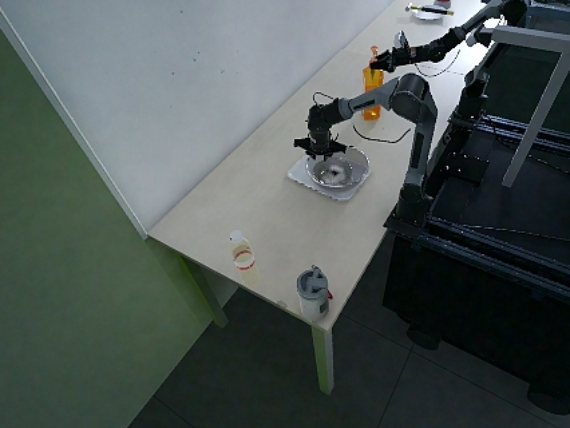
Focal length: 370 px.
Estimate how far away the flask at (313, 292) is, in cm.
89.5
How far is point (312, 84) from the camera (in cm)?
176.3
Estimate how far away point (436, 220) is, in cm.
111.5
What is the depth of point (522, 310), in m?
1.09
